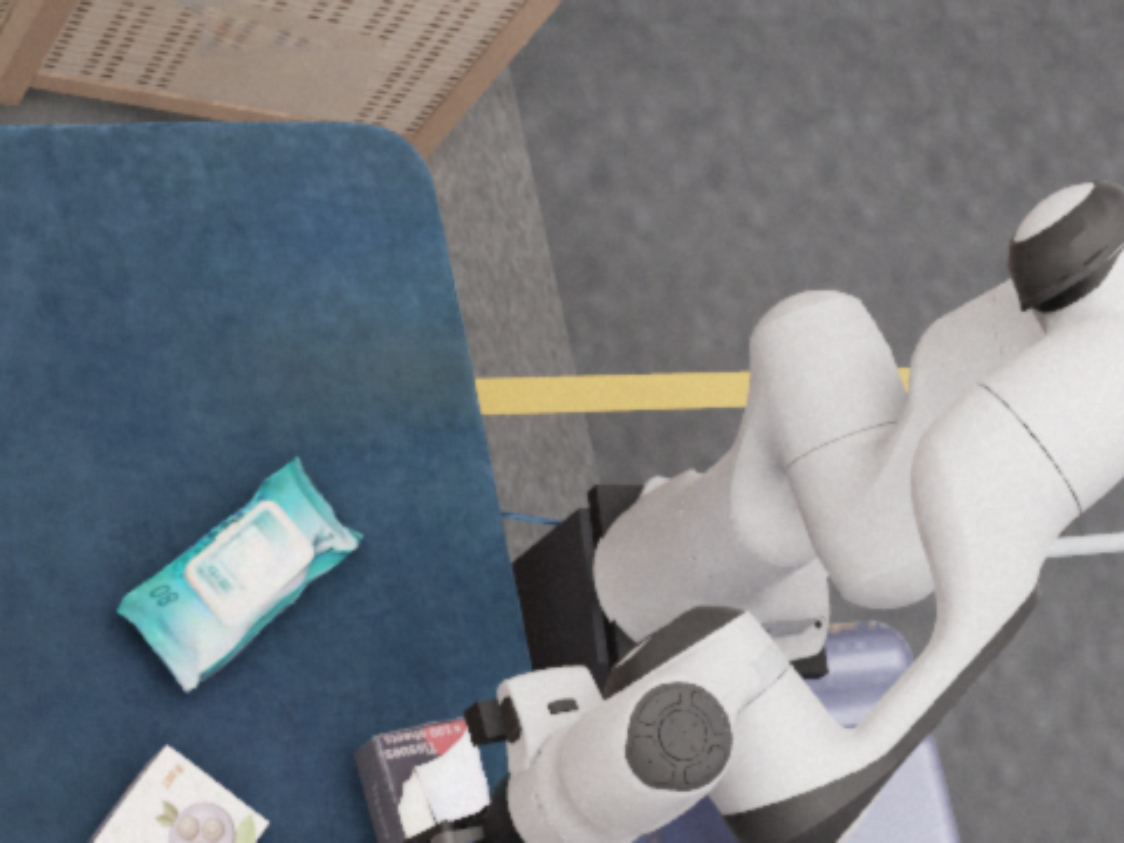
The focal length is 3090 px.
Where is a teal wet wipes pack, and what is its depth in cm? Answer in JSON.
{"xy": [272, 567], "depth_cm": 247.7}
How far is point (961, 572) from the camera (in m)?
2.012
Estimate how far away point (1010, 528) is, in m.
2.005
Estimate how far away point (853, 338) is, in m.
2.373
